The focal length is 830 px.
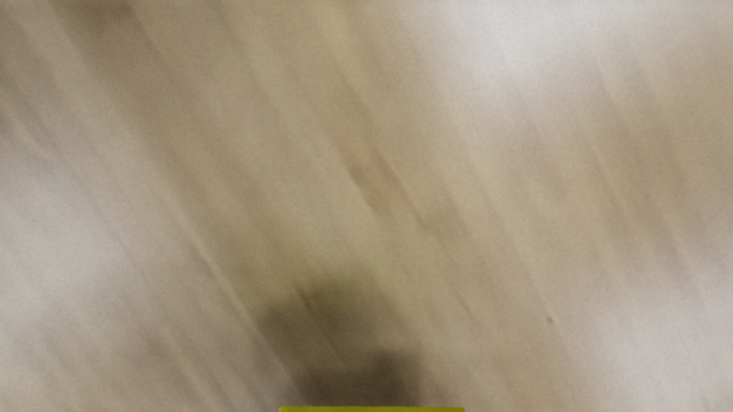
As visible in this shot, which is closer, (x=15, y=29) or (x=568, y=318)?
(x=15, y=29)

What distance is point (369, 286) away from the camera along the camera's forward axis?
0.187m

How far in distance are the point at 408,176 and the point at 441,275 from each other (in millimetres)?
25

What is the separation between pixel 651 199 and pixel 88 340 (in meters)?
0.130

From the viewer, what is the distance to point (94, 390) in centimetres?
19.4

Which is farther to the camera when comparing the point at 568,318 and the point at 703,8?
the point at 568,318

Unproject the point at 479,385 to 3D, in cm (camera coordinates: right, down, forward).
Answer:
(2.7, 4.3, 19.7)

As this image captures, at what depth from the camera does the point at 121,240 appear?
181mm

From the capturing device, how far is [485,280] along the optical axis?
0.187m

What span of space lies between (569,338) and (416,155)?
58 mm

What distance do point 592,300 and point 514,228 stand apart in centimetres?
2.6

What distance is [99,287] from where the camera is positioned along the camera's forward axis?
185 mm

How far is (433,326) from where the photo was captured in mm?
191

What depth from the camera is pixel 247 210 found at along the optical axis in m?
0.180

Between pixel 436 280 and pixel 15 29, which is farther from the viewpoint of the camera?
pixel 436 280

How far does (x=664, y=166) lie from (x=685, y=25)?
0.099 ft

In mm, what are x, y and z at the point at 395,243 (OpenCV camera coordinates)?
(6, 8, 183)

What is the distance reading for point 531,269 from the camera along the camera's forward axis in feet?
0.612

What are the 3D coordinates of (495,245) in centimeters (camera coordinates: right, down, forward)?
(2.9, 0.9, 18.4)

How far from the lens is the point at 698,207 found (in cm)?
18.2

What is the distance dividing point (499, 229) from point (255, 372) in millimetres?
66
